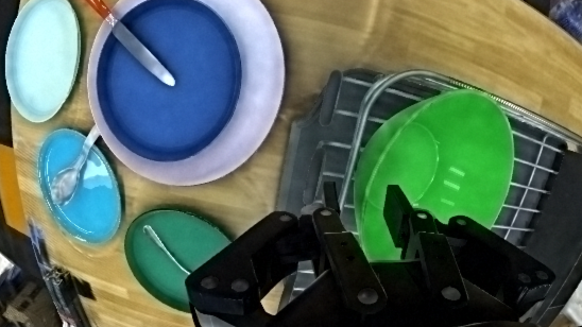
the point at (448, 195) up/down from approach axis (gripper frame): down 38 mm
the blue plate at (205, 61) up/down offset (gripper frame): up 91 mm
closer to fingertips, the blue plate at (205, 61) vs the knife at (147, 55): the blue plate
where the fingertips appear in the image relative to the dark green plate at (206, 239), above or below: above
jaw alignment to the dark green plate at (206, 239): left 171 mm, then down 129 mm
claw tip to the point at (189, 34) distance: 250 mm
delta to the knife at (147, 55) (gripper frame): left 213 mm, then up 105 mm, then forward 130 mm
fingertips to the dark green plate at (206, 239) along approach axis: 140 mm
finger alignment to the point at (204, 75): left 148 mm, then up 75 mm
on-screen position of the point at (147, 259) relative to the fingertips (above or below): below
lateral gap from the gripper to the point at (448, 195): right 103 mm
